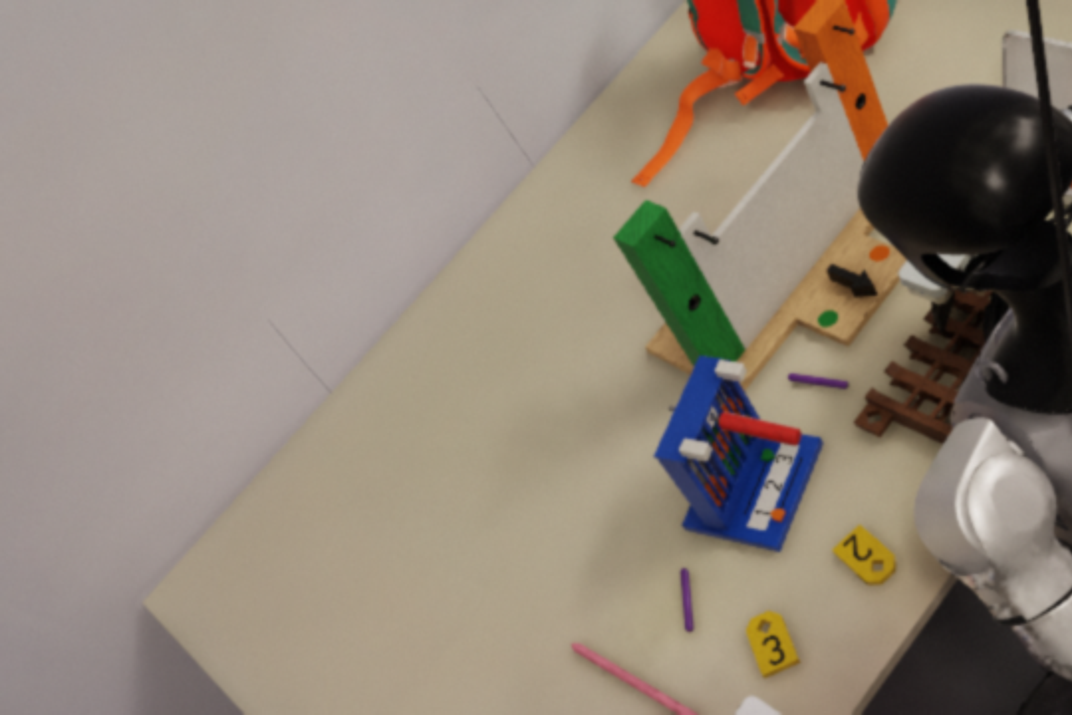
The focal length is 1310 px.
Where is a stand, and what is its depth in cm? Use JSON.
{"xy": [737, 286], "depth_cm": 134.1}
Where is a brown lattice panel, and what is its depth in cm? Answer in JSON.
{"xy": [880, 408], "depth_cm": 128.0}
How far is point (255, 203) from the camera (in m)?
1.47
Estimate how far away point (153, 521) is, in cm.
152.7
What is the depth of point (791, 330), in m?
1.39
